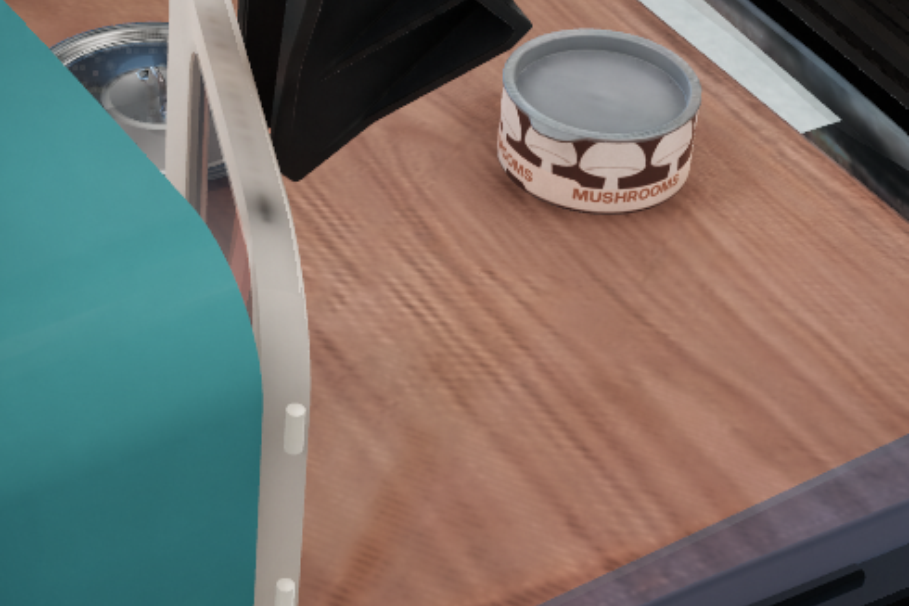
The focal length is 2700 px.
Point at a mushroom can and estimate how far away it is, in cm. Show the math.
Pixel: (646, 176)
Edges: (497, 142), (689, 170)
Span in pixels = √((689 - 497)² + (170 - 142)²) = 194 px
True span ≈ 6.5 cm
Distance = focal length × true span / span in pixels = 2700 × 6.5 / 194 = 90.5 cm
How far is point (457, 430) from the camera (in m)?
0.81
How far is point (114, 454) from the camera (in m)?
0.63
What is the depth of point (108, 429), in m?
0.62
